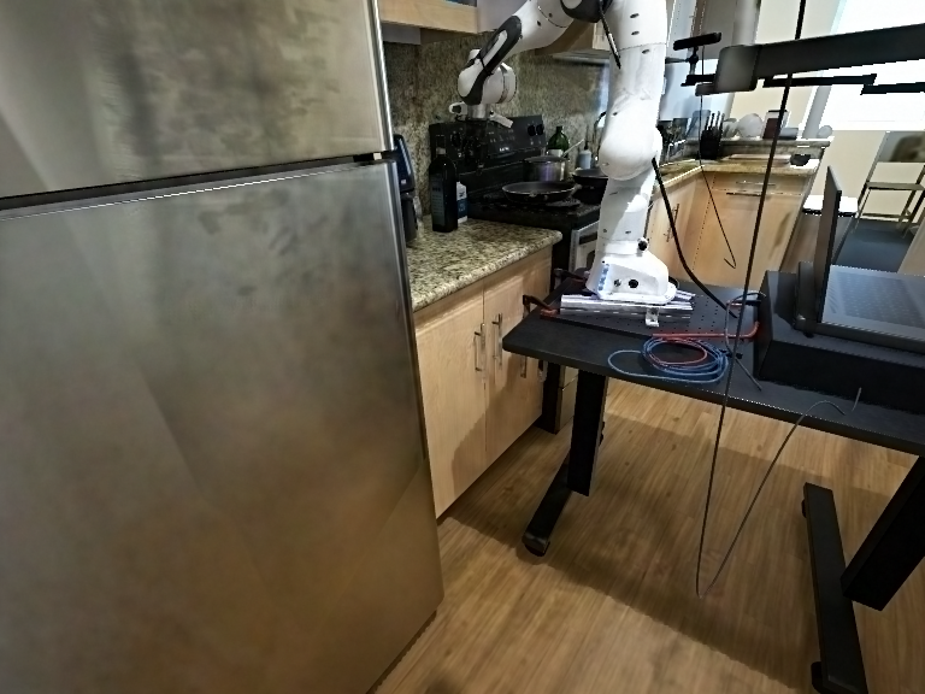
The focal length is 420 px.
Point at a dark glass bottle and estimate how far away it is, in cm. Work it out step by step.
Location: (440, 183)
Edge pixels: (441, 149), (444, 233)
Size in pixels = sqrt((444 - 441)**2 + (233 - 149)**2) = 84 px
Real size ~ 27.0 cm
Distance = focal length * real size / size in pixels = 420 * 27.0 / 84 = 135.0 cm
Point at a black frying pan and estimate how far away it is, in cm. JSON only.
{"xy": [549, 189], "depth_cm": 172.6}
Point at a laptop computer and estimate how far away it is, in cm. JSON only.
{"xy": [836, 304], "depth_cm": 84.9}
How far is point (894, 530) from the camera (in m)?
0.996
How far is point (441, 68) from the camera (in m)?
1.610
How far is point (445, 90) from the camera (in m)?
1.656
